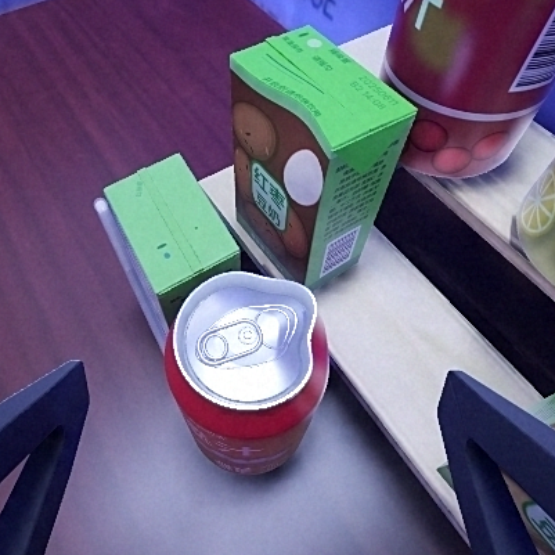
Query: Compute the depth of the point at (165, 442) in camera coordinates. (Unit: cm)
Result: About 26 cm.
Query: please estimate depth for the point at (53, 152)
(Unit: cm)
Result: About 36 cm.
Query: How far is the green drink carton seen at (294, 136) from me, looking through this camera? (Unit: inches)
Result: About 7 in.
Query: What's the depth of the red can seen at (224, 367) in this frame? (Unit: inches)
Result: About 6 in.
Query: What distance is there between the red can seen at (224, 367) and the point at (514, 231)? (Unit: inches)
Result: About 5 in.
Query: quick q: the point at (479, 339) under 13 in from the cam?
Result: Yep.
